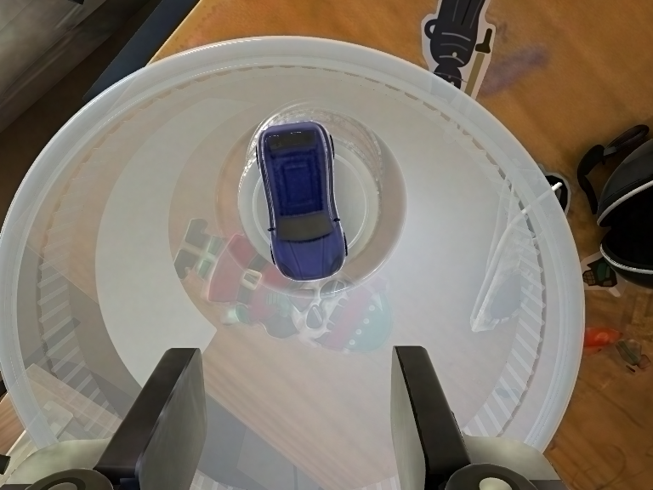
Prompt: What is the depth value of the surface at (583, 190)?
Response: 341 millimetres

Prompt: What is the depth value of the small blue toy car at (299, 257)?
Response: 219 millimetres

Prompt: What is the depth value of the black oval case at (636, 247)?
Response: 358 millimetres

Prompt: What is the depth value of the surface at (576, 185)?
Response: 356 millimetres

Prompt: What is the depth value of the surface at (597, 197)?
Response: 358 millimetres

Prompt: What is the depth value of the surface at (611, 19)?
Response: 326 millimetres

